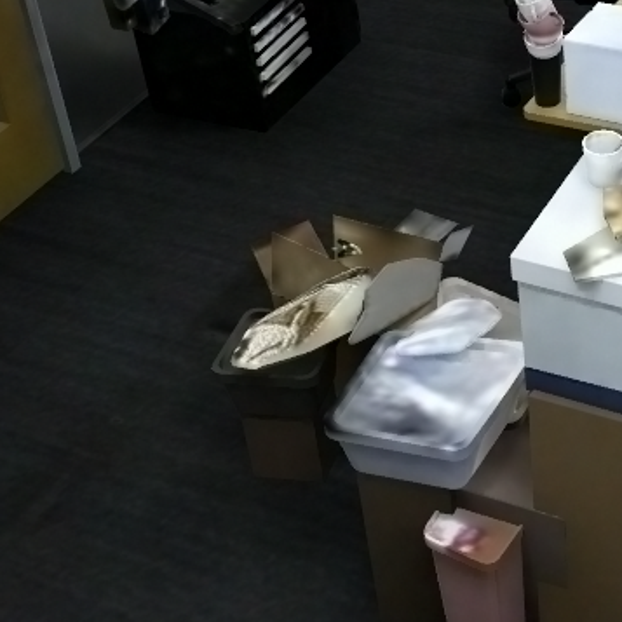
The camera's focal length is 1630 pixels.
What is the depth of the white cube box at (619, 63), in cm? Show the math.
True size: about 23.5 cm
Opposite edges: (619, 5), (619, 123)
Apparent size = 123 - 5 = 118 px
Distance = focal length * true size / apparent size = 1630 * 23.5 / 118 = 324.6 cm
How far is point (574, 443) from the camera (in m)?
2.835
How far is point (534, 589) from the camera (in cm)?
313.2
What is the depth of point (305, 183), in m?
4.688
